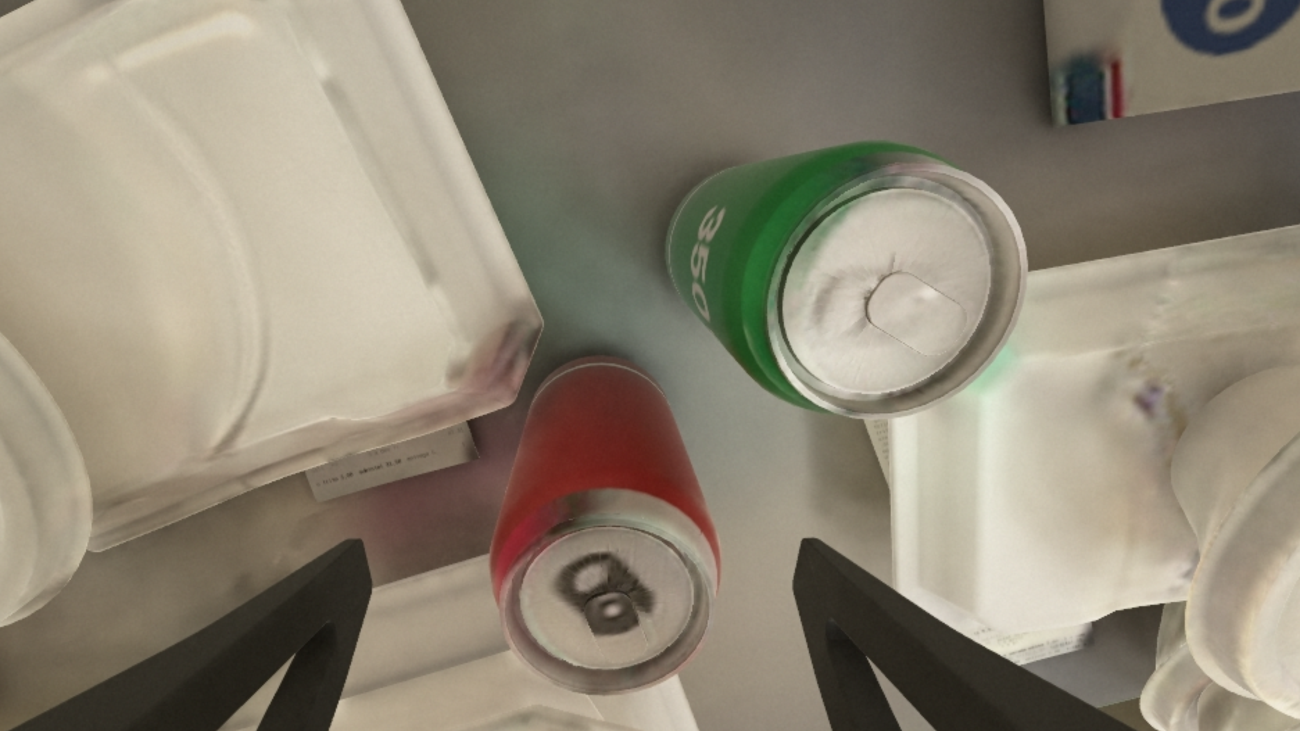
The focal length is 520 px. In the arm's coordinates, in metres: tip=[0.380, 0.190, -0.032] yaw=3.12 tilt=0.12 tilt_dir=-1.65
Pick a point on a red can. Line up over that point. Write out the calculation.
Red can: pixel (570, 584)
Where the gripper would land: (584, 496)
Gap right in the image ≈ -0.004 m
Gap up in the image ≈ -0.022 m
Image right, in the arm's axes = (cos(yaw), sin(yaw)) = (cos(3.12), sin(3.12)) = (-1.000, 0.022)
Image up, in the arm's axes = (-sin(yaw), cos(yaw)) = (-0.022, -1.000)
Move = gap right × image right + gap up × image up = -0.004 × (-1.000, 0.022) + (-0.022) × (-0.022, -1.000) = (0.004, 0.022) m
Goal = tip + move = (0.380, 0.190) + (0.004, 0.022) = (0.384, 0.212) m
Distance to move = √(0.004² + 0.022²) = 0.022 m
Lined up before the move (within 0.02 m)? 0.022 ≥ 0.02, so no
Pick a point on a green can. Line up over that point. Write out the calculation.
Green can: pixel (858, 303)
Where the gripper would land: (584, 496)
Gap right in the image ≈ 0.059 m
Gap up in the image ≈ 0.050 m
Image right, in the arm's axes = (cos(yaw), sin(yaw)) = (cos(3.12), sin(3.12)) = (-1.000, 0.022)
Image up, in the arm's axes = (-sin(yaw), cos(yaw)) = (-0.022, -1.000)
Move = gap right × image right + gap up × image up = 0.059 × (-1.000, 0.022) + 0.050 × (-0.022, -1.000) = (-0.060, -0.049) m
Goal = tip + move = (0.380, 0.190) + (-0.060, -0.049) = (0.320, 0.141) m
Distance to move = √((-0.060)² + (-0.049)²) = 0.077 m
Lined up before the move (within 0.02 m)? 0.077 ≥ 0.02, so no
